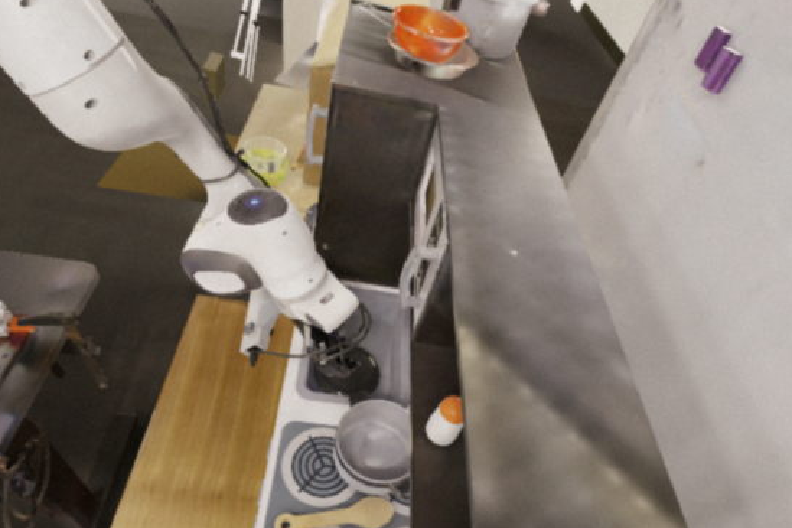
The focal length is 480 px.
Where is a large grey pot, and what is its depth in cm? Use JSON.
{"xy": [495, 38], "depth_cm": 74.3}
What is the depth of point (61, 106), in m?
0.440
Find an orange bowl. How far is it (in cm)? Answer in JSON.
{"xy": [429, 31], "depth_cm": 72.5}
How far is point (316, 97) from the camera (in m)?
1.159
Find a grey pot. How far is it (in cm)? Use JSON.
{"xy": [359, 452], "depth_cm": 70.1}
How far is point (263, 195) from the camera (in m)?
0.579
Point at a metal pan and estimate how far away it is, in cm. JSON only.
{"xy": [447, 67], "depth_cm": 66.3}
